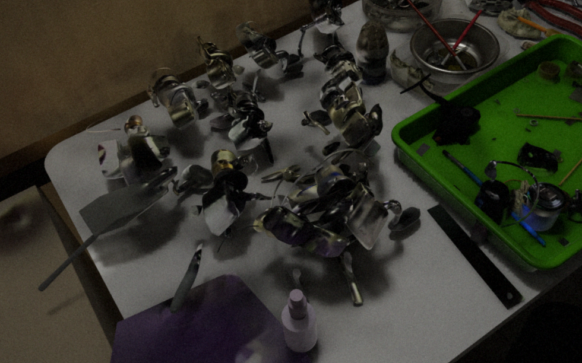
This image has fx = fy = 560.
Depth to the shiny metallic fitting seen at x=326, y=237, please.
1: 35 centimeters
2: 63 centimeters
2
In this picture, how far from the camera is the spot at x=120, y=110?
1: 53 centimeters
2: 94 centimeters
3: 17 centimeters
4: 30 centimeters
2
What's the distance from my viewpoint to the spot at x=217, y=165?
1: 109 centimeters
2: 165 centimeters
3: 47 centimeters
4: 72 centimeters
4
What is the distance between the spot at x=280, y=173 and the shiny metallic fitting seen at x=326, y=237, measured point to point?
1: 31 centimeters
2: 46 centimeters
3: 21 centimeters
3
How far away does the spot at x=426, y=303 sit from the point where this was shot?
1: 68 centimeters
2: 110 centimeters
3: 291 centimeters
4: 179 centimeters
1
